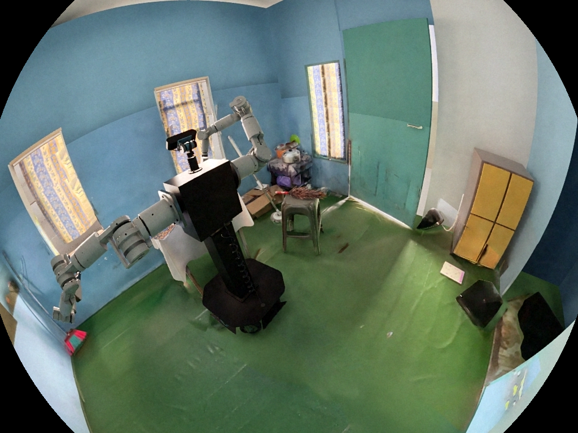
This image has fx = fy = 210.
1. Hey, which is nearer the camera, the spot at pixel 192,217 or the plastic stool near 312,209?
spot at pixel 192,217
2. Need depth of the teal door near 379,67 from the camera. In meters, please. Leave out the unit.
1.45
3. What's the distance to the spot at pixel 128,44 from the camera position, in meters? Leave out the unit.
0.99
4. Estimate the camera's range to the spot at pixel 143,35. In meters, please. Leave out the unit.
1.04
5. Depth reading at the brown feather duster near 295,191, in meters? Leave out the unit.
1.76
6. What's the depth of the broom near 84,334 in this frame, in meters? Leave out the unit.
1.10
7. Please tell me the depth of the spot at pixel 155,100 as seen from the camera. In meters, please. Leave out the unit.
1.42
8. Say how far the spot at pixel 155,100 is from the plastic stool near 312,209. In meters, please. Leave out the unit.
1.73
